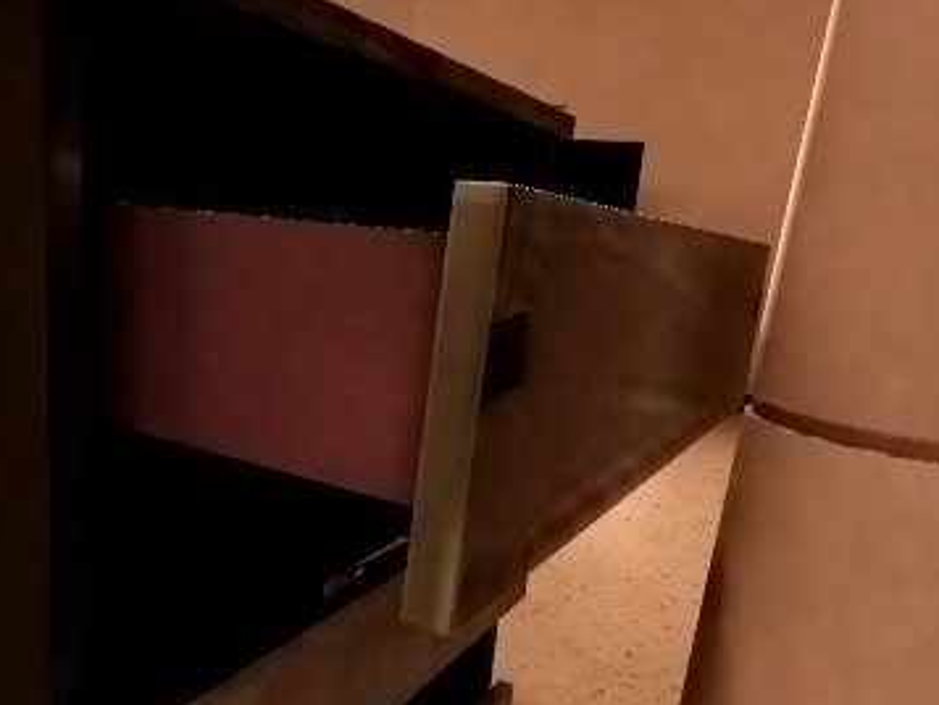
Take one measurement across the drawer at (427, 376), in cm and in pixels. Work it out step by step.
Real size ≈ 14.9 cm
Endpoints: (425, 229), (432, 633)
Size in the image = √((432 − 425)² + (633 − 229)²) = 404 px
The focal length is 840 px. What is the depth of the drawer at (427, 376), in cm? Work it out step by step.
Depth = focal length × real size / size in the image = 840 × 14.9 / 404 = 31.0 cm
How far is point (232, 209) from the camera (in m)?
1.061
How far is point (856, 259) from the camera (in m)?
0.389
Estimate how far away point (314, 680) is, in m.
0.600
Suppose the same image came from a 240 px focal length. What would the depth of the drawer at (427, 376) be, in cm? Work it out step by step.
Depth = focal length × real size / size in the image = 240 × 14.9 / 404 = 8.9 cm
